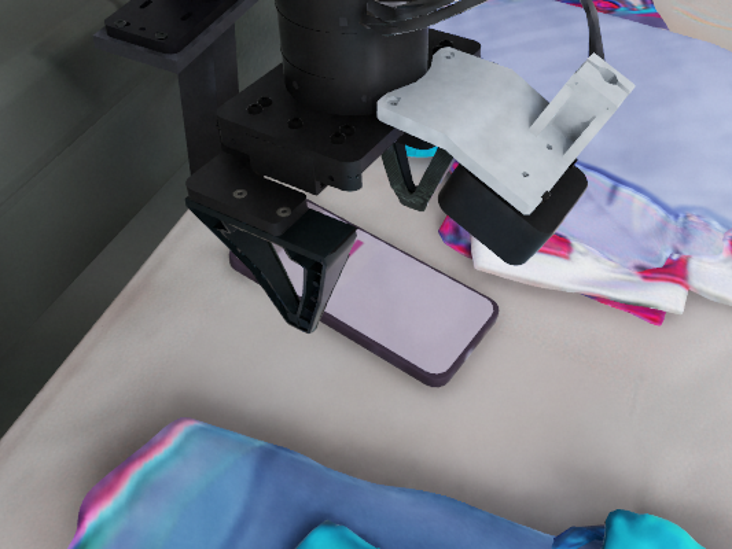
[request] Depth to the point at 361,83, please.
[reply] 28.9 centimetres.
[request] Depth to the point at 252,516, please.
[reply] 36.0 centimetres.
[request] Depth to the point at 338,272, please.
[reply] 31.3 centimetres.
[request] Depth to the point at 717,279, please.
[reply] 51.8 centimetres.
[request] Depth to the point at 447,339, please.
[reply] 47.5 centimetres.
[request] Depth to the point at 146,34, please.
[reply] 65.8 centimetres.
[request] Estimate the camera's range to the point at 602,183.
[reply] 53.7 centimetres.
